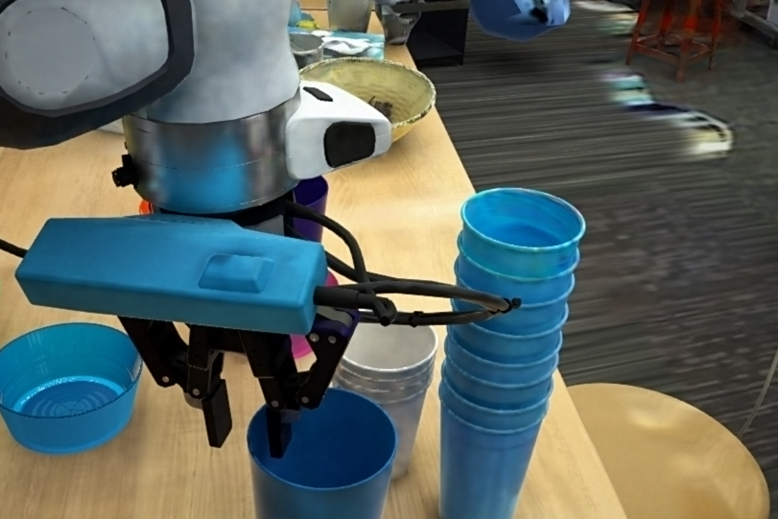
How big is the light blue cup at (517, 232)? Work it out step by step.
Actual size ≈ 7.0 cm
Edges: (462, 221), (578, 244)
Size in pixels = √((578 - 462)² + (244 - 221)²) = 118 px
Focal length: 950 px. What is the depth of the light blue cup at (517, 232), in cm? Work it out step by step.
Depth = focal length × actual size / size in pixels = 950 × 7.0 / 118 = 56.4 cm
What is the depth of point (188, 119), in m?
0.42
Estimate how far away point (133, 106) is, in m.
0.39
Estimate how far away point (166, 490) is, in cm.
70.8
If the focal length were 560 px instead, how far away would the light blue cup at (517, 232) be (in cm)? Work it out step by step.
Depth = focal length × actual size / size in pixels = 560 × 7.0 / 118 = 33.2 cm
